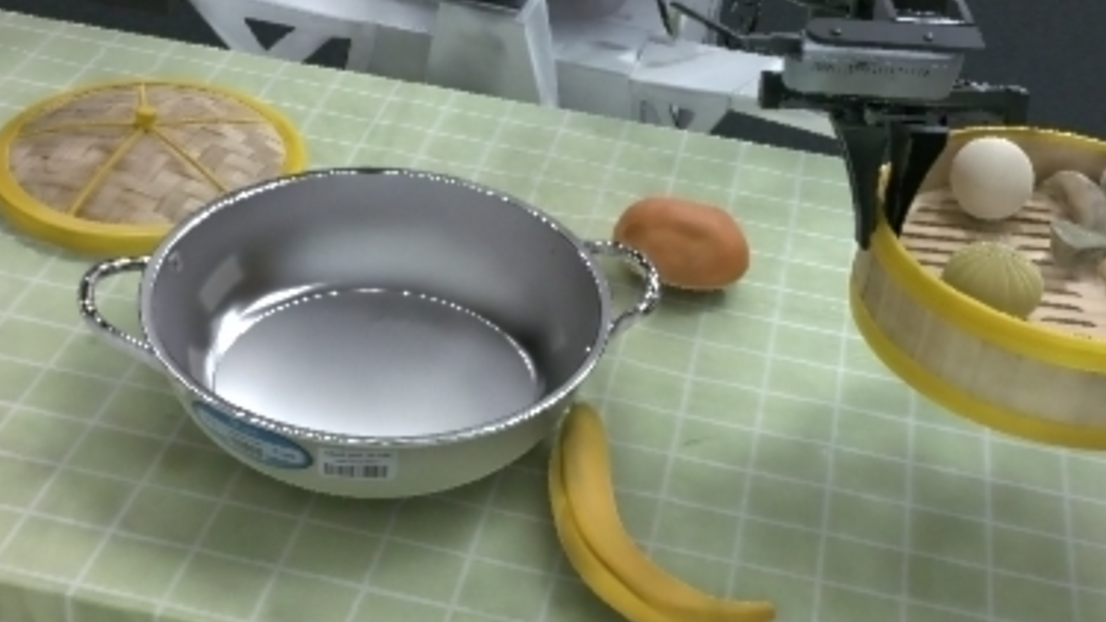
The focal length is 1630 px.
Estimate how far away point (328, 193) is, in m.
1.072
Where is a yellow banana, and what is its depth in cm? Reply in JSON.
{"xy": [576, 446], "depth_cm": 91.8}
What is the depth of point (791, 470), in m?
0.978
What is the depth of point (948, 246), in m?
0.943
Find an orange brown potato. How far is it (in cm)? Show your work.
Location: (665, 231)
Edges: (614, 227), (748, 257)
Apparent size = √((748 - 614)² + (257 - 227)²) = 137 px
Real size ≈ 9.3 cm
Distance = focal length × real size / apparent size = 1630 × 9.3 / 137 = 110.6 cm
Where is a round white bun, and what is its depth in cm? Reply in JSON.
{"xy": [992, 181], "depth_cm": 94.4}
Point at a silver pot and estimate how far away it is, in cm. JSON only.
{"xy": [302, 290], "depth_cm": 107.3}
